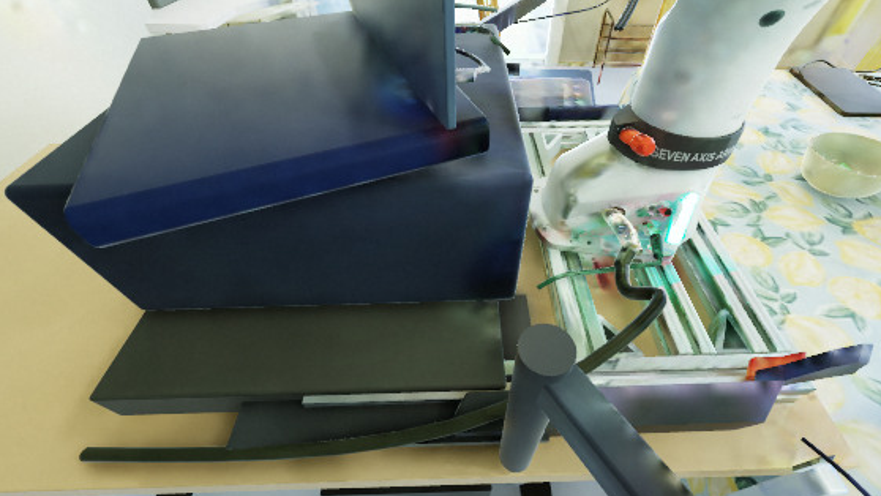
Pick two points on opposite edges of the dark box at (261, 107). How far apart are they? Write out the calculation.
Real size ≈ 25.8 cm
Edge pixels: (90, 150), (454, 60)
Size in pixels = sqrt((454 - 90)^2 + (150 - 60)^2) = 375 px
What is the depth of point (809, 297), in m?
0.53
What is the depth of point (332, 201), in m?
0.29
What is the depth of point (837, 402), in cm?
43.3
